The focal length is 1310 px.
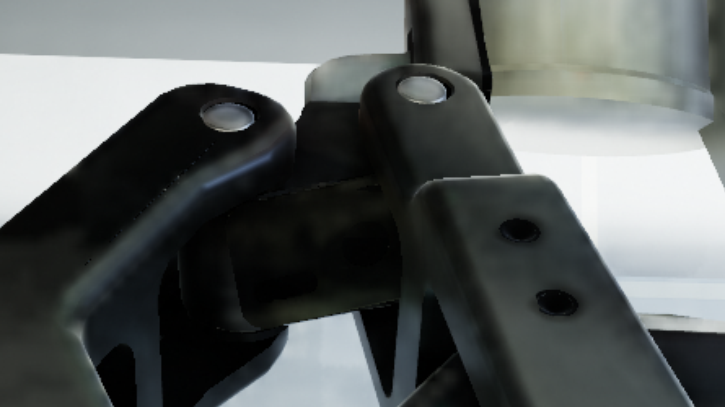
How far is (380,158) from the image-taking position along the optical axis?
0.12m

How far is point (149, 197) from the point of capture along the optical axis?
0.11 metres

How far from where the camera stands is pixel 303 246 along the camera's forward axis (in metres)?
0.12

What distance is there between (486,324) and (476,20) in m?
0.06

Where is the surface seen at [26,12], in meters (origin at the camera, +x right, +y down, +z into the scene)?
(-0.095, -0.054, 0.368)

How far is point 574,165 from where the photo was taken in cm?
42.6

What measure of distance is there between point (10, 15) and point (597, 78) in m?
0.25

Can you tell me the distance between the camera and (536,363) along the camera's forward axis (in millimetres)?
84

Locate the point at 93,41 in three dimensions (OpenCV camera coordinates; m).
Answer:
(-0.082, -0.050, 0.398)

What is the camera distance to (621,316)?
0.293ft

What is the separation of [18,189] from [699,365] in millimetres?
345

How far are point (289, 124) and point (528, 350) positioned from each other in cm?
4.1

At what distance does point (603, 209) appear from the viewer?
42.5 centimetres

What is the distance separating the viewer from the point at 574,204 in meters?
0.42

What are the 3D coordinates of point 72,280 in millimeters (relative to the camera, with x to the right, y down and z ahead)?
(-21, 6, 96)

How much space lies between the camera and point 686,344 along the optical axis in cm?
9.8

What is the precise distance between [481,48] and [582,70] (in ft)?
0.08
